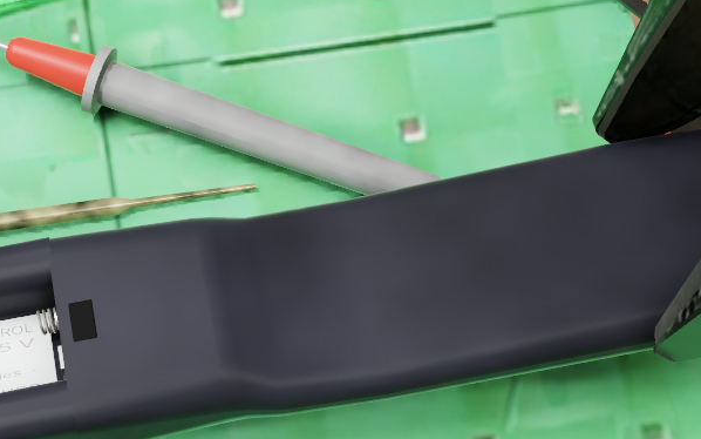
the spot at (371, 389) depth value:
43.8 centimeters
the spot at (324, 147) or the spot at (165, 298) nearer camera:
the spot at (165, 298)
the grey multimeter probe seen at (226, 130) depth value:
50.6 centimeters
